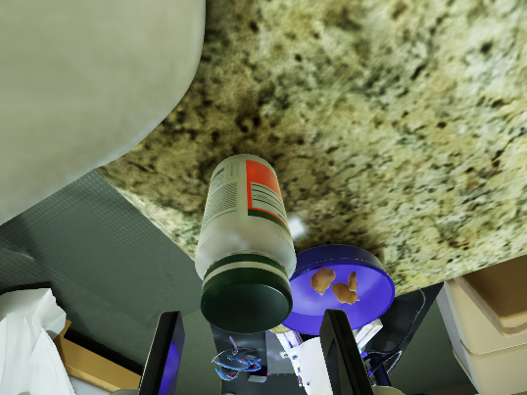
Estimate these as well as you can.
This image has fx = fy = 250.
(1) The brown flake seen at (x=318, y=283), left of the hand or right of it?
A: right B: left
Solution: A: right
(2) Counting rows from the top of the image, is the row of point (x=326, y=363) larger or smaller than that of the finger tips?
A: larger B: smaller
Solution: A: larger
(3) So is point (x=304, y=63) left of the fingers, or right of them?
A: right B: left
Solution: A: right
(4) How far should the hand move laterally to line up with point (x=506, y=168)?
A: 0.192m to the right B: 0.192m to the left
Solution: A: 0.192m to the right
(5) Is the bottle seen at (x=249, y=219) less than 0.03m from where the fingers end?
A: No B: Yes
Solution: A: No
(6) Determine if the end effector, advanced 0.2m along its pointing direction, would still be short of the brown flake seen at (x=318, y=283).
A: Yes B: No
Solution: B: No
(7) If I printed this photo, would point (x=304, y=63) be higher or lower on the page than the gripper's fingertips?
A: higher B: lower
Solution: A: higher
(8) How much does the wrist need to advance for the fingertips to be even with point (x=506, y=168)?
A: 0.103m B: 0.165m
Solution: A: 0.103m
